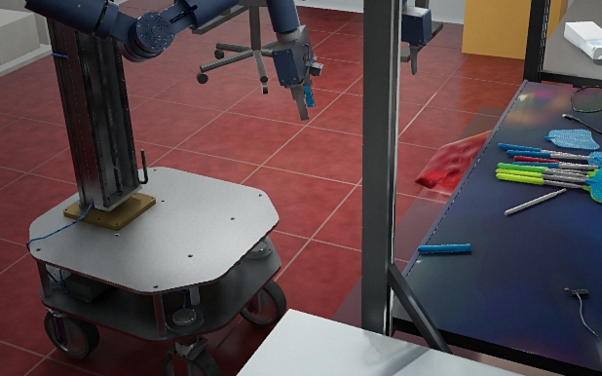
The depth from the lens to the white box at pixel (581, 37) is 230 centimetres.
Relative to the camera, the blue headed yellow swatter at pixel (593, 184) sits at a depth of 158 centimetres.
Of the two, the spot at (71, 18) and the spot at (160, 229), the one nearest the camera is the spot at (71, 18).
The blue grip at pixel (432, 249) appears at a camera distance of 141 centimetres.
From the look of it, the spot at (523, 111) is 195 centimetres from the camera.
